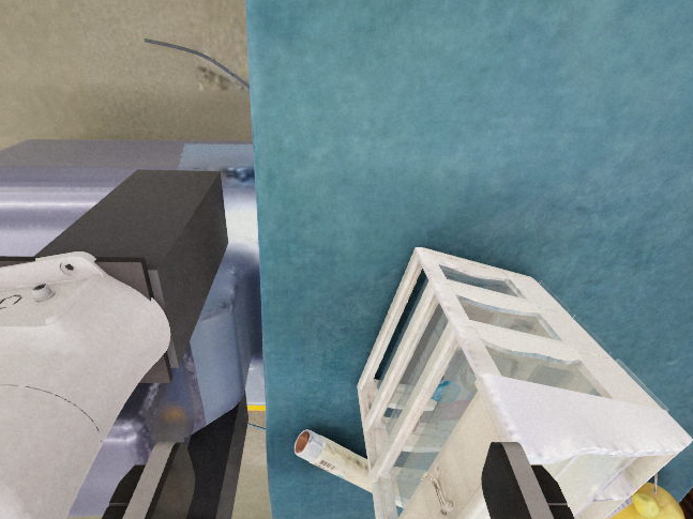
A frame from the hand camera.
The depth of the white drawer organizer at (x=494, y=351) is 0.323 m.
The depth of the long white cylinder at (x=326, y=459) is 0.546 m.
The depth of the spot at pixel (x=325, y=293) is 0.457 m.
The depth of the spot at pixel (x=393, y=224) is 0.420 m.
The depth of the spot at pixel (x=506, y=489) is 0.104 m.
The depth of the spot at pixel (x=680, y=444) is 0.271 m.
